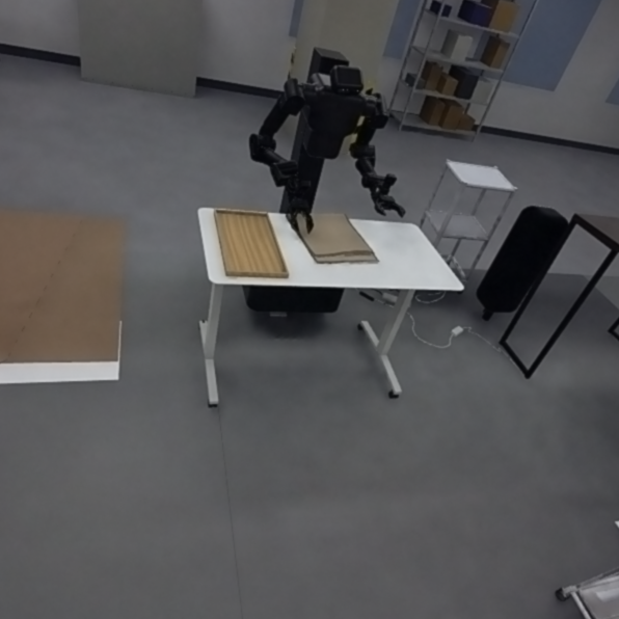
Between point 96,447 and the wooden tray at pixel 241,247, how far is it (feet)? Around 3.5 ft, point to point.
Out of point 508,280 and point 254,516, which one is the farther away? My answer is point 508,280.
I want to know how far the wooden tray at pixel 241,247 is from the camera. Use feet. Depth: 7.0 ft.
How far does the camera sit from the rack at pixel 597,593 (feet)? It's about 6.7 ft away.
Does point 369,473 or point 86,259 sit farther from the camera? Point 86,259 is further.
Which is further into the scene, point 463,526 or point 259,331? Point 259,331, I'd say.
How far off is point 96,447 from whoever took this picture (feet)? Looks like 7.0 ft.
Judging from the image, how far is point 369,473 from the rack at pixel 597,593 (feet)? approx 3.5 ft
